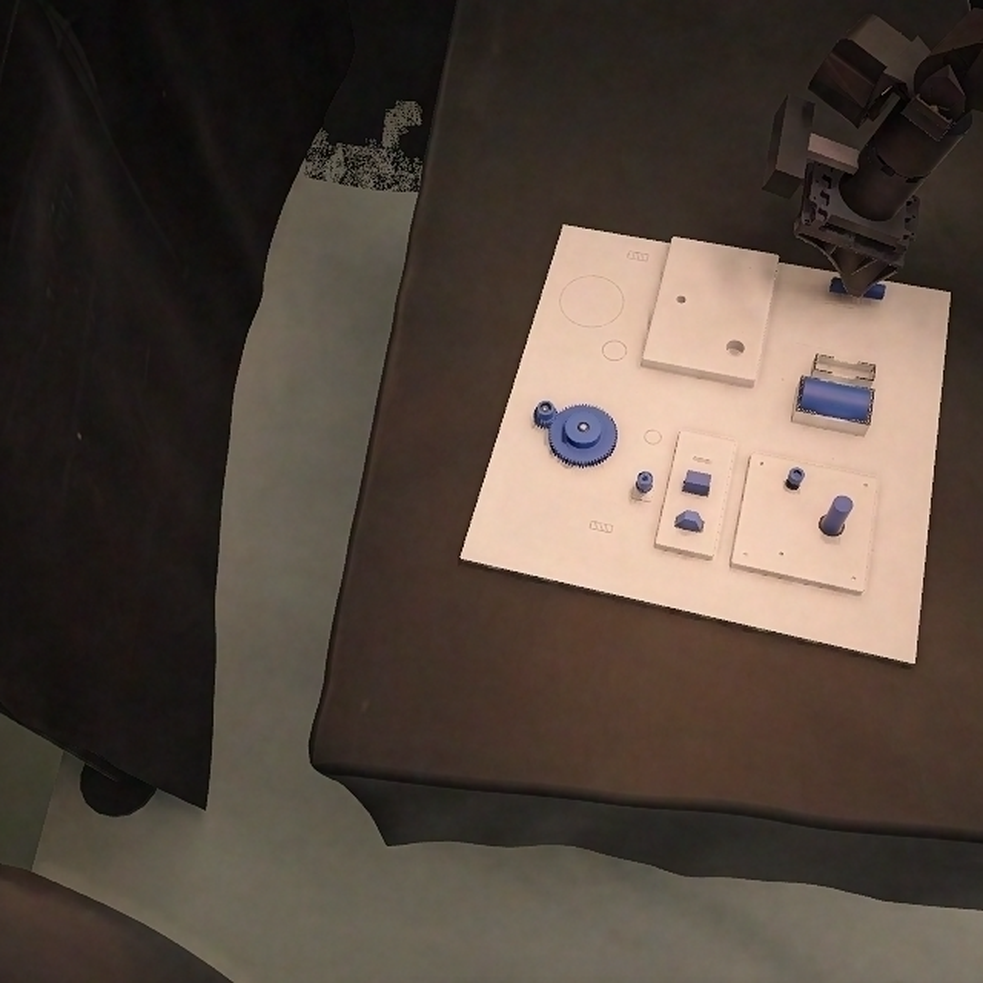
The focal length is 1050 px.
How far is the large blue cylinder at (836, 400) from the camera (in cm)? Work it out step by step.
Real span ≈ 6.0 cm
Endpoints: (800, 394), (869, 406)
Apparent span = √((869 − 800)² + (406 − 394)²) = 70 px
Distance from the camera = focal length × real span / apparent span = 1050 × 6.0 / 70 = 90.0 cm
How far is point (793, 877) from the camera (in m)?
1.029
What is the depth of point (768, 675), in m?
0.853
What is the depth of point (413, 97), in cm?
221.4
